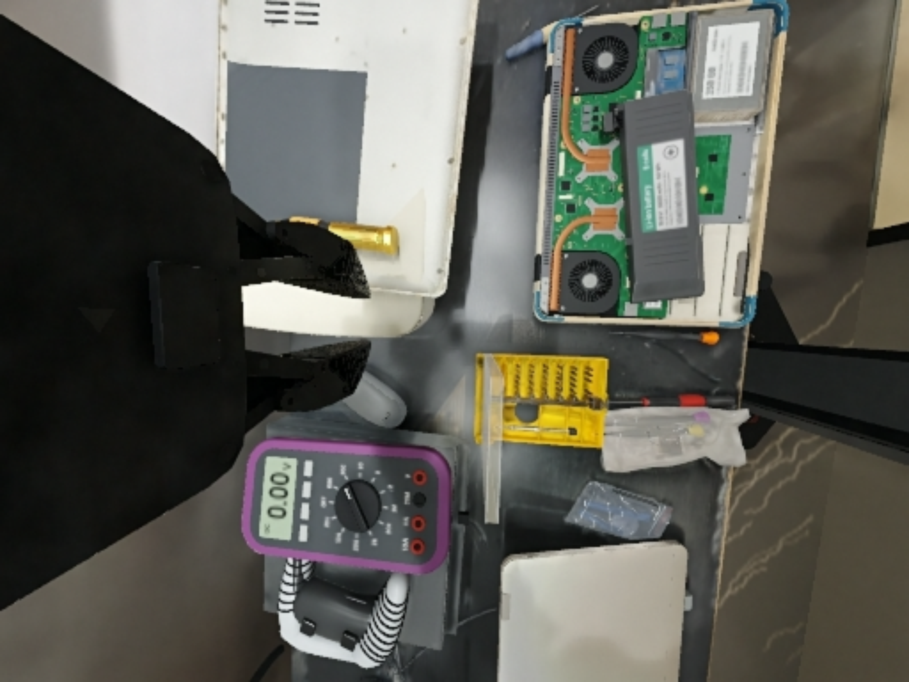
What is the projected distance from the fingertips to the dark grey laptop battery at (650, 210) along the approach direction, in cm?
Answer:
12.2
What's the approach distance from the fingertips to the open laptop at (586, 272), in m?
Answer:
0.136
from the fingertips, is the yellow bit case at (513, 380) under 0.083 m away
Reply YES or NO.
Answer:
NO
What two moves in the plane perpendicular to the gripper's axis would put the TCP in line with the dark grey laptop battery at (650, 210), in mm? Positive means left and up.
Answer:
(-262, 116)
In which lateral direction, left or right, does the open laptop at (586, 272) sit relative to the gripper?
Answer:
right
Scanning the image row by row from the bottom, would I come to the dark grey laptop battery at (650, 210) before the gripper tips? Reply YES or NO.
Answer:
NO
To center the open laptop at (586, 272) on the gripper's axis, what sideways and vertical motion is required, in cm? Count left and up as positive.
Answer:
(-20.5, 5.5)
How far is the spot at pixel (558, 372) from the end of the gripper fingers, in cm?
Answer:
23.7
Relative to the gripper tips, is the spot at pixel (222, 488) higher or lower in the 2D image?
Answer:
lower
